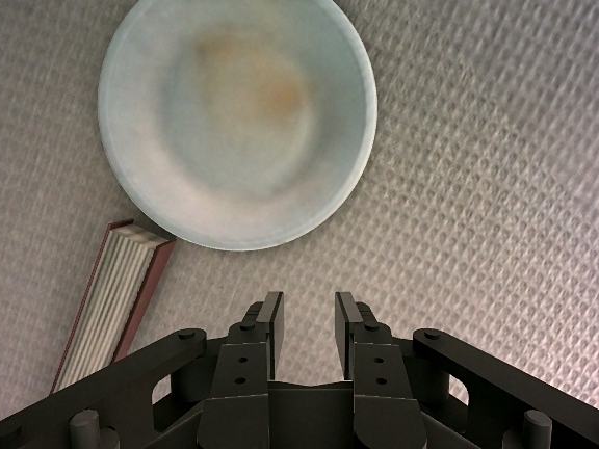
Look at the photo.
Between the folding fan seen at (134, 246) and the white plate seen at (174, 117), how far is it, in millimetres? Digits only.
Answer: 88
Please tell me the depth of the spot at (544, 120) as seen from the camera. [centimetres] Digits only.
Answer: 23.0
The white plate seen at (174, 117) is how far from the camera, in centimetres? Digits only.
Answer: 23.4
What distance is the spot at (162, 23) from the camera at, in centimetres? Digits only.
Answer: 21.5
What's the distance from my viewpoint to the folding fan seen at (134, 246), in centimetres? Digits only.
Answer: 21.9
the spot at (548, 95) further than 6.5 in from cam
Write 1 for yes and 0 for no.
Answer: 1
